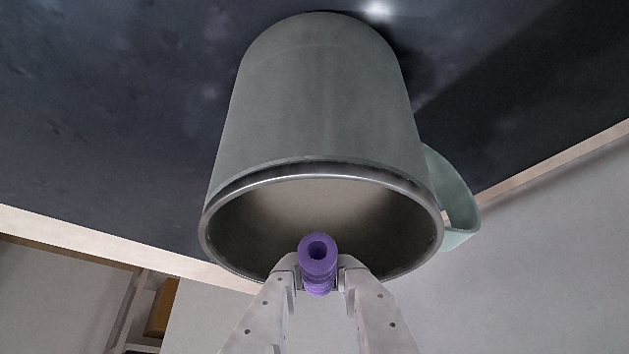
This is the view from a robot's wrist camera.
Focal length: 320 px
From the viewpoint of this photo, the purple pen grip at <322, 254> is one hundred ten millimetres away.
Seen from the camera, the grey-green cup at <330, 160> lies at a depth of eighty-seven millimetres.
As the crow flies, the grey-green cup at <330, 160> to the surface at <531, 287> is one hundred ninety-nine millimetres.
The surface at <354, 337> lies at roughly three hundred nine millimetres from the camera.
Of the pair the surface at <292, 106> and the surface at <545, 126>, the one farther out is the surface at <545, 126>.
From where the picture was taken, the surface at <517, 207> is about two hundred thirty-six millimetres away.
